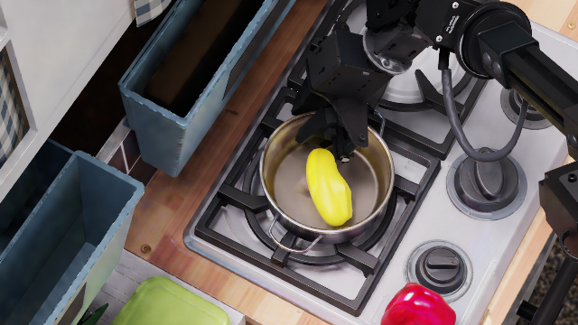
- Of pixel column 450, row 2 and pixel column 351, row 245, which lies nearer to the camera?
= pixel column 450, row 2
- Of pixel column 131, row 54 and pixel column 165, row 67, which lies nearer to the camera?
= pixel column 165, row 67
- Of pixel column 88, row 69 and the knob located at column 487, row 185, which lies nearer to the camera?
= pixel column 88, row 69
- distance camera the yellow banana located at column 333, row 203
Answer in mm.
= 1068
- I'd like the distance from the camera to pixel column 221, row 115. Answer in mm.
= 1155
- Could you estimate how far pixel column 369, row 213 is from the camera? Answer in mm.
= 1085
